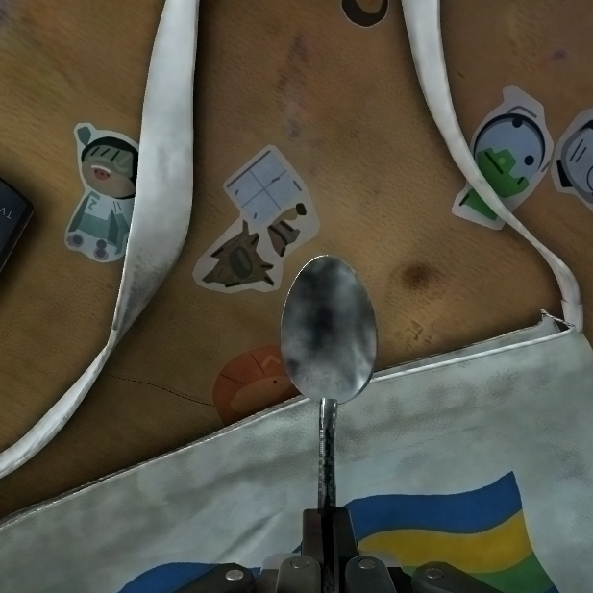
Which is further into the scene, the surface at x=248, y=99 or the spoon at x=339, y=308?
In terms of distance to the camera, between the surface at x=248, y=99 and the spoon at x=339, y=308 the larger belongs to the surface at x=248, y=99.
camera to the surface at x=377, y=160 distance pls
In this image, the depth of the surface at x=377, y=160 is roughly 26.4 cm.
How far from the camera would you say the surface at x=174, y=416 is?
Seen from the camera, the surface at x=174, y=416 lies at a depth of 28.8 cm.
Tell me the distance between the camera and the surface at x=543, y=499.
From the lens, the surface at x=543, y=499 is about 28.9 cm away.
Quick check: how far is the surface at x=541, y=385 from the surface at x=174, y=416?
In the real scene, the surface at x=541, y=385 and the surface at x=174, y=416 are separated by 17.9 cm, point to point.
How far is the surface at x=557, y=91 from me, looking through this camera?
The surface at x=557, y=91 sits 25.8 cm from the camera.
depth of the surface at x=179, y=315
In camera coordinates, the surface at x=179, y=315 has a depth of 27.8 cm.
